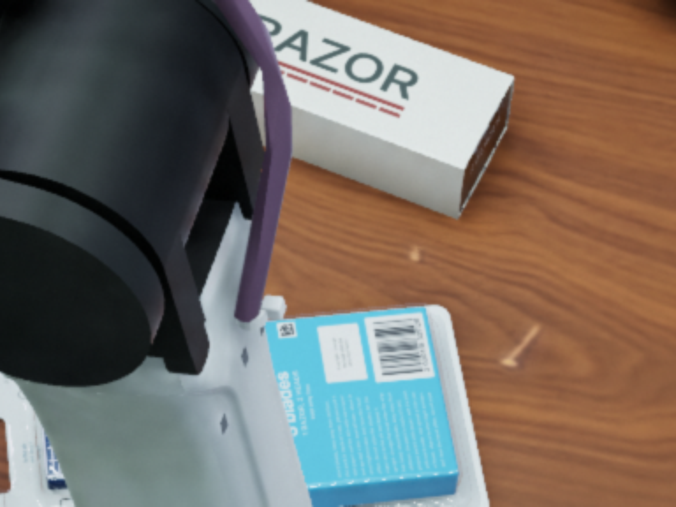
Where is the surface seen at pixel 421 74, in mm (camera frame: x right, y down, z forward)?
(35, -75, 1136)

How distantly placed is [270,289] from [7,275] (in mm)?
501

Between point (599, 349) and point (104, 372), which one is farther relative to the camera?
point (599, 349)

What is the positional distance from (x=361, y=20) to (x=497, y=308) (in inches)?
6.49

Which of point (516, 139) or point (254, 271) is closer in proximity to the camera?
point (254, 271)

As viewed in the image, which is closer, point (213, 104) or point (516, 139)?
point (213, 104)

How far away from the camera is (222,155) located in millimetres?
663

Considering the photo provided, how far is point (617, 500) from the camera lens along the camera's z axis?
1055 millimetres

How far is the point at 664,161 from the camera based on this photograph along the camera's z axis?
45.59 inches

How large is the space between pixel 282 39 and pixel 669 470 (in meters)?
0.25

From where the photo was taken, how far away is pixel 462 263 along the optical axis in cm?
112.1

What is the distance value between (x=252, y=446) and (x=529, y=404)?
0.39 meters

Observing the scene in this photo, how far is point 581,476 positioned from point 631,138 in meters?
0.17

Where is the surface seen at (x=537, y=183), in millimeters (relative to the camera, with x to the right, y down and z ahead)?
(85, -30, 1148)

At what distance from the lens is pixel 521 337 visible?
1.10m

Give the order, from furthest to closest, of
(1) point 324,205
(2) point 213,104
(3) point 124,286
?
(1) point 324,205, (2) point 213,104, (3) point 124,286

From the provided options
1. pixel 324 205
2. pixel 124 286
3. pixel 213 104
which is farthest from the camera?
pixel 324 205

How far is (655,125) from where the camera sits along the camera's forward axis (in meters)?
1.17

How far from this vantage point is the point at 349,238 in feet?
3.70

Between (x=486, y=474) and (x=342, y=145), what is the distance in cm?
15.9

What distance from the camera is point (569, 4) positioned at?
121.0 cm

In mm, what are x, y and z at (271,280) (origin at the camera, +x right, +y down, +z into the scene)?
(-27, 11, 1112)

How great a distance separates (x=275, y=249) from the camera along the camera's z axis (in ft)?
3.68
